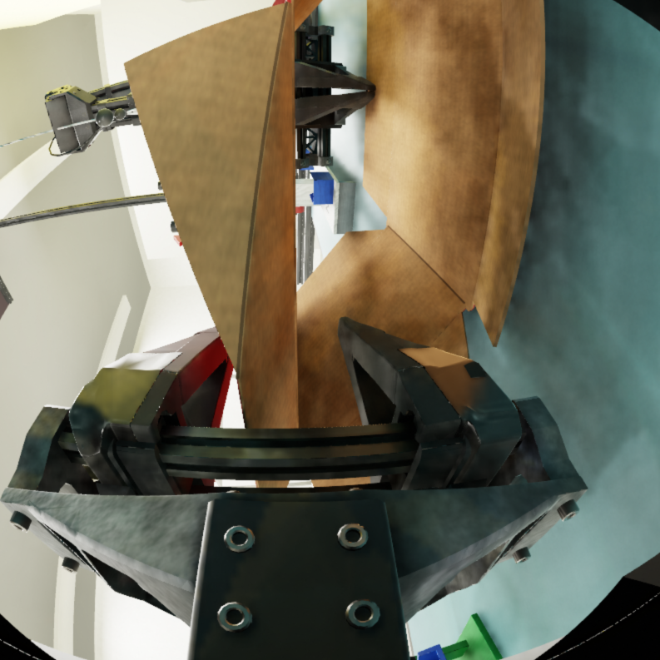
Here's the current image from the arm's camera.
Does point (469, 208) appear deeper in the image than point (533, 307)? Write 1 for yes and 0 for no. 1
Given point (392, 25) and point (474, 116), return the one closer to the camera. point (474, 116)
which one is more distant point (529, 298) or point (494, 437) point (529, 298)
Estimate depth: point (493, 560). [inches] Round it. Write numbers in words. three inches
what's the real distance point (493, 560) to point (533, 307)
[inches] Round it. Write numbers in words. four inches
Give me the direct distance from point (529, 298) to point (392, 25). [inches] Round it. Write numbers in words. eight inches
